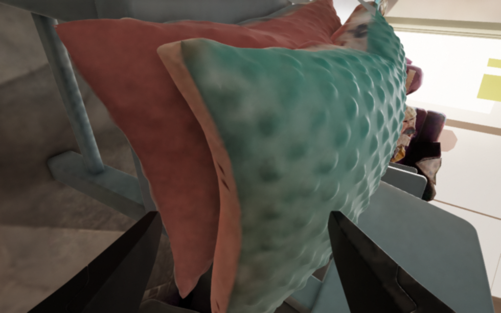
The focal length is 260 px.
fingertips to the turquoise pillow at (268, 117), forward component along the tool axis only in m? 0.024
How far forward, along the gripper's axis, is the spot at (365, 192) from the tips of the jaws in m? 0.067
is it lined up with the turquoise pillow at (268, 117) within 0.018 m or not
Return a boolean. False
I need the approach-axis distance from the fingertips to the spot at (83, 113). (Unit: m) 0.241
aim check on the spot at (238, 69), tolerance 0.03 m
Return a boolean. False
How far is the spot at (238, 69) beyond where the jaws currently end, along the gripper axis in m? 0.030
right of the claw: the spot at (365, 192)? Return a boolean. True
